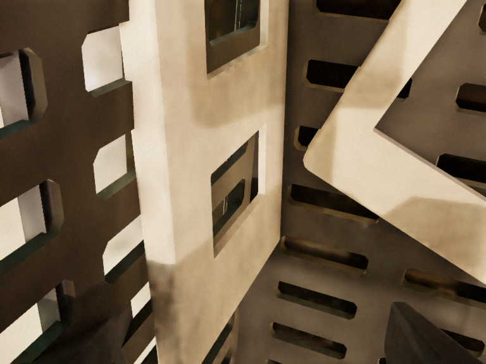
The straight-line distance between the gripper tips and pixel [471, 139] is 2.9 inches.
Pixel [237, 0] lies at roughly 6.3 inches from the camera.
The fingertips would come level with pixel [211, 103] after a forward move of 0.5 inches.
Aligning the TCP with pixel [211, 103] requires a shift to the left.
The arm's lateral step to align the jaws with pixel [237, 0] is 0.4 inches to the left.
